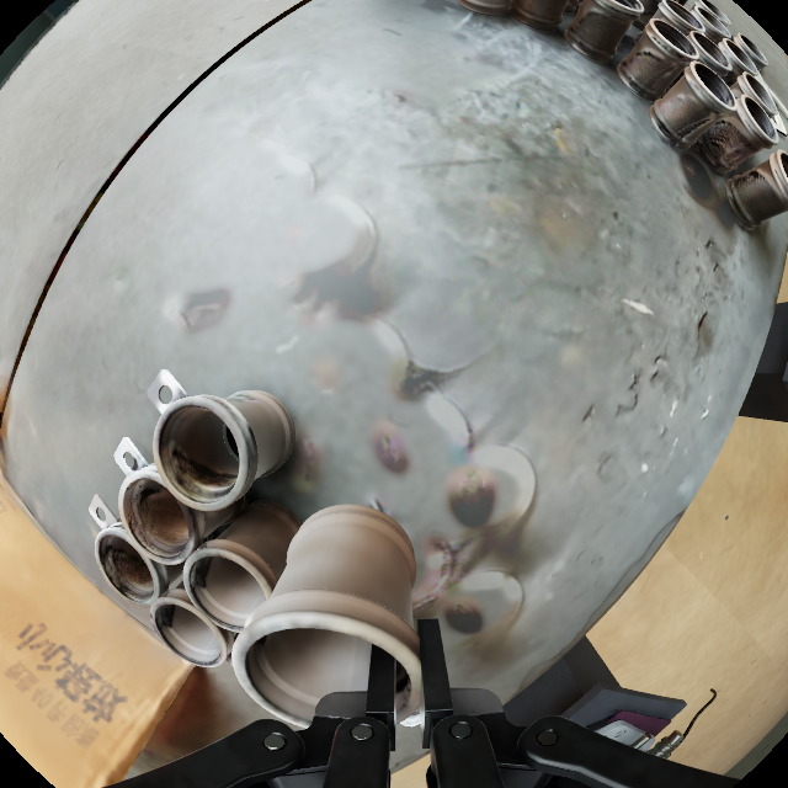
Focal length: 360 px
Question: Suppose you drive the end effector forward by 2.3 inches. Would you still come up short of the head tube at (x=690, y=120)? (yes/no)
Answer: yes

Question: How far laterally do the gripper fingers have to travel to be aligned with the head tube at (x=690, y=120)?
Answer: 10.3 inches right, roughly.

